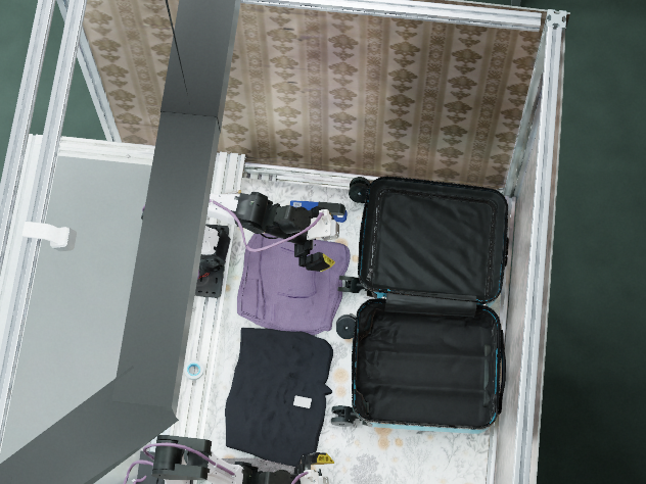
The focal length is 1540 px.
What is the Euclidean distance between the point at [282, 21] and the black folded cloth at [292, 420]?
1.04 m.

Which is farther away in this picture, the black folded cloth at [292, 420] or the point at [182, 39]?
The black folded cloth at [292, 420].

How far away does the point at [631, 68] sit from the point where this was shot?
5.09 m.

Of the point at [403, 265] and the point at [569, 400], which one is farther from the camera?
The point at [569, 400].

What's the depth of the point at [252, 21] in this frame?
3.46 m.

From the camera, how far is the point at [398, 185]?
4.01 m.

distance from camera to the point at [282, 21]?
3.44 m.

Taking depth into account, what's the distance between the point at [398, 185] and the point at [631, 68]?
1.43 m.

